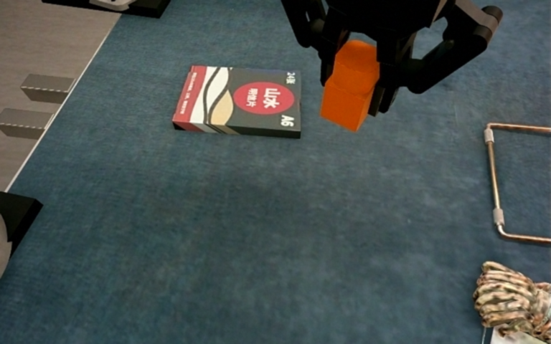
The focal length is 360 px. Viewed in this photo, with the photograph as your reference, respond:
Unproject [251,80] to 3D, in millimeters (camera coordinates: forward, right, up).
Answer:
(466, -31, 119)

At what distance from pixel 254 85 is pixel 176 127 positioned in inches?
4.38

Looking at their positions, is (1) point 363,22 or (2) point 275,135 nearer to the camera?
(1) point 363,22

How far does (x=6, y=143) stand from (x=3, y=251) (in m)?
1.283

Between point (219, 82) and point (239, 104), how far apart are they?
0.048 metres

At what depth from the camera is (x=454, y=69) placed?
0.663ft

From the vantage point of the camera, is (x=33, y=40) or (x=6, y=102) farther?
(x=33, y=40)

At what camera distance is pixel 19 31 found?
5.620ft

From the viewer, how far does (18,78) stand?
1.546m

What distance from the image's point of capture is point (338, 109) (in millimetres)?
265

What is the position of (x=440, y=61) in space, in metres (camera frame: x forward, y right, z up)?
(0.203, 0.093, 0.063)

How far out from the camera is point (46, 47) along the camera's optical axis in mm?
1651

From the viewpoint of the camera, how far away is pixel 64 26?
1.733m

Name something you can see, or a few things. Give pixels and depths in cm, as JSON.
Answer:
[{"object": "orange block", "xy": [345, 86], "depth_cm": 24.6}]

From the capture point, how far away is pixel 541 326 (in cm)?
29.2

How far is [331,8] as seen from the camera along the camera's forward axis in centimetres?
21.1

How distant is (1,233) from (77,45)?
1595mm

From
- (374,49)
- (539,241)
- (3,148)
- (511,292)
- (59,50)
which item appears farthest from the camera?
(59,50)
